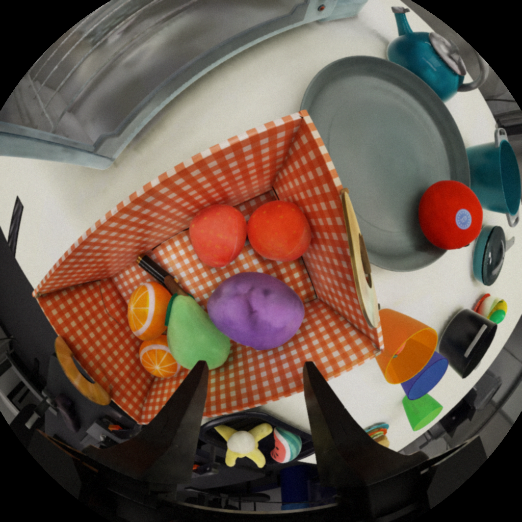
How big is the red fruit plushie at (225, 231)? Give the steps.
True size ≈ 4.8 cm
Edge pixels: (193, 248), (246, 221)
Size in pixels = √((246 − 193)² + (248 − 221)²) = 59 px
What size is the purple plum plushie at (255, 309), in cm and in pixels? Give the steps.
True size ≈ 7.5 cm
Edge pixels: (218, 286), (294, 334)
Size in pixels = √((294 − 218)² + (334 − 286)²) = 90 px
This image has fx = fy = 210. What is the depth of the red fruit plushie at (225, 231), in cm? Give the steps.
Distance = focal length × true size ÷ size in pixels = 210 × 4.8 ÷ 59 = 17.1 cm
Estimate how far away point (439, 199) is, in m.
0.151
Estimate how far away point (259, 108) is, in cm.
17.4
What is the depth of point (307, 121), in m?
0.092
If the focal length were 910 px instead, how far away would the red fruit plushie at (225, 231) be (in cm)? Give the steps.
Distance = focal length × true size ÷ size in pixels = 910 × 4.8 ÷ 59 = 74.0 cm
